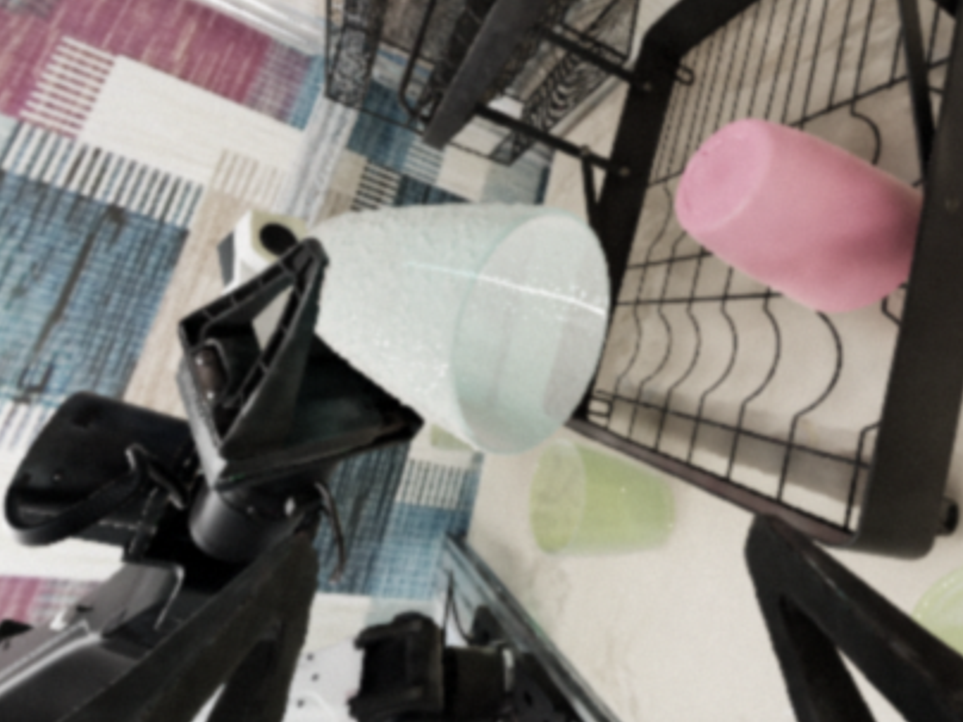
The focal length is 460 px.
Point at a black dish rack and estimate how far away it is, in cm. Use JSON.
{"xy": [897, 520], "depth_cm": 18.3}
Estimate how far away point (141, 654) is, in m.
0.272
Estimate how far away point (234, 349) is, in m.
0.180
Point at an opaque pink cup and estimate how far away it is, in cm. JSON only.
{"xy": [825, 256], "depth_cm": 21.6}
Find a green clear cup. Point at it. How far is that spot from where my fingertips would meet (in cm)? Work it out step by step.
Where the fingertips would meet: at (532, 556), depth ≈ 9.6 cm
Green clear cup: at (566, 503), depth ≈ 38.3 cm
Forward = object depth - fingertip depth = 38.3 - 9.6 = 28.7 cm
Right of the fingertips ≈ 3.3 cm
Down from the fingertips ≈ 11.0 cm
Straight-line distance = √(forward² + right² + down²) = √(28.7² + 3.3² + 11.0²) = 30.9 cm
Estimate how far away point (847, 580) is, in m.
0.073
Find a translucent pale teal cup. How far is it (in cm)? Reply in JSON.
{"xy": [482, 368], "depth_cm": 19.3}
